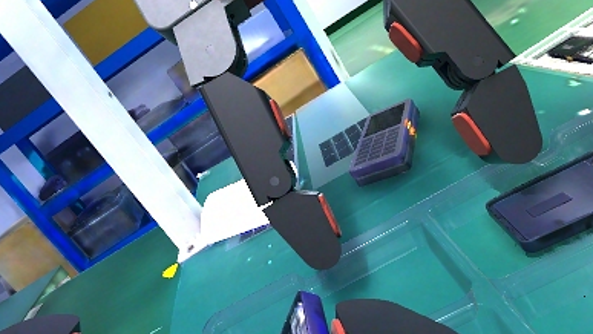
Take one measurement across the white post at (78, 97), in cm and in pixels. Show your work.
Physical size: about 5.6 cm
Opposite edges: (63, 110), (102, 79)
Apparent size = sqrt((102 - 63)^2 + (110 - 79)^2) = 50 px
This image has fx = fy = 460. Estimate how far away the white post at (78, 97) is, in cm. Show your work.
Depth = focal length * physical size / apparent size = 460 * 5.6 / 50 = 51.5 cm
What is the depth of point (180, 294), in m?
0.469
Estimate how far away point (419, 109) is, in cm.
51.0
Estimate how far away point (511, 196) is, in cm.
28.9
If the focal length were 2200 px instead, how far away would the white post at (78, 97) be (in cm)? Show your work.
Depth = focal length * physical size / apparent size = 2200 * 5.6 / 50 = 246.4 cm
